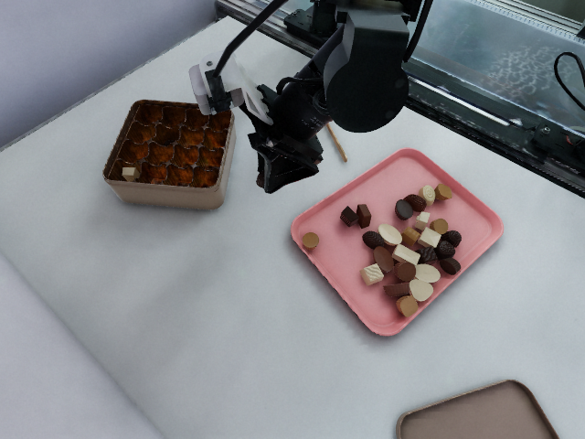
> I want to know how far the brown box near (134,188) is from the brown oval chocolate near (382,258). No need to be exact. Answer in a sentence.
The segment joining the brown box near (134,188) and the brown oval chocolate near (382,258) has a length of 0.40m.
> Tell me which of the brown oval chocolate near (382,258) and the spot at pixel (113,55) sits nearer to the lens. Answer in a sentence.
Of the brown oval chocolate near (382,258) and the spot at pixel (113,55), the shallower in depth is the brown oval chocolate near (382,258).
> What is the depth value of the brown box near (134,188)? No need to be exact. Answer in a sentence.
Seen from the camera, the brown box near (134,188) lies at a depth of 0.44m.
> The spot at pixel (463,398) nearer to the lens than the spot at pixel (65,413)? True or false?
false
